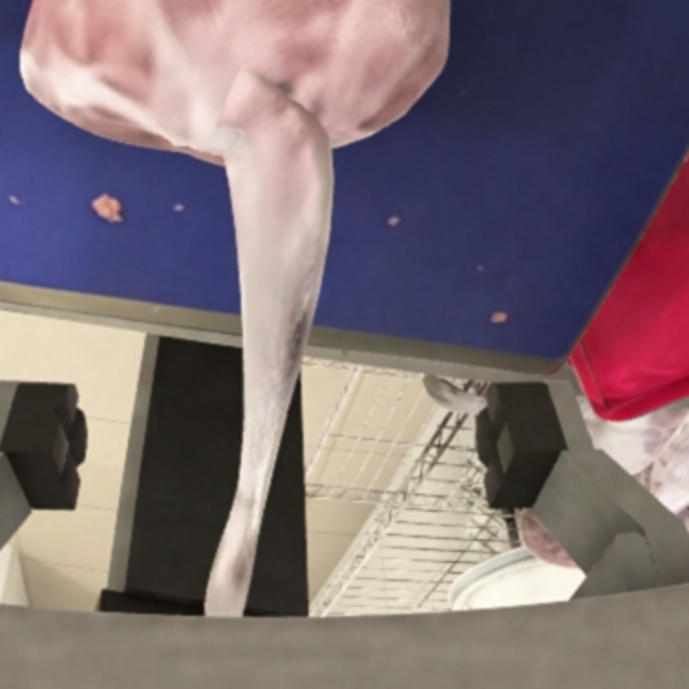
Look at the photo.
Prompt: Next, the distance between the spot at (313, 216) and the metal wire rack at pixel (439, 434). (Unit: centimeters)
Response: That's roughly 62.5 cm.

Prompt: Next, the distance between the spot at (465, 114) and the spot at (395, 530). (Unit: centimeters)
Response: That's roughly 190.5 cm.

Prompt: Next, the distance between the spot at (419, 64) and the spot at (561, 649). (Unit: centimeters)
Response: That's roughly 11.5 cm.

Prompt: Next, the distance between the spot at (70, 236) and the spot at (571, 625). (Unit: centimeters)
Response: That's roughly 21.3 cm.

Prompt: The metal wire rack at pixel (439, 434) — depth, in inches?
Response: About 29.8 in from the camera.

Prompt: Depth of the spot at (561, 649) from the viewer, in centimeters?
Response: Maybe 8.1 cm.

